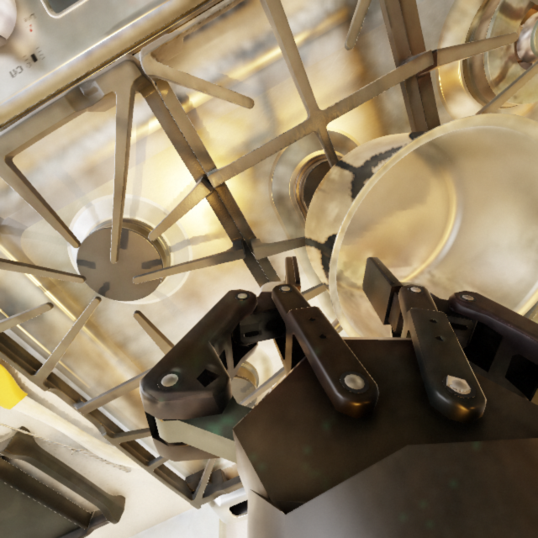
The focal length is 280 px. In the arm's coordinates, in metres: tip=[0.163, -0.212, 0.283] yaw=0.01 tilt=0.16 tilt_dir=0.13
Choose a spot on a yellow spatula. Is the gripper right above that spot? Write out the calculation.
Yellow spatula: pixel (10, 399)
Where the gripper would land: (277, 208)
Error right in the image ≈ -0.331 m
Error up in the image ≈ -0.211 m
Image right, in the arm's axes = (cos(yaw), sin(yaw)) = (cos(0.01), sin(0.01)) = (1.000, 0.010)
Image up, in the arm's axes = (-sin(yaw), cos(yaw)) = (-0.010, 1.000)
Move = error right * image right + error up * image up = -0.331 * (1.000, 0.010) + (-0.211) * (-0.010, 1.000) = (-0.329, -0.214) m
New position = tip + move = (0.163, -0.212) + (-0.329, -0.214) = (-0.166, -0.426) m
Length of the move = sqrt((-0.329)^2 + (-0.214)^2) = 0.392 m
Lined up (within 0.02 m)? 0.392 >= 0.02, so no
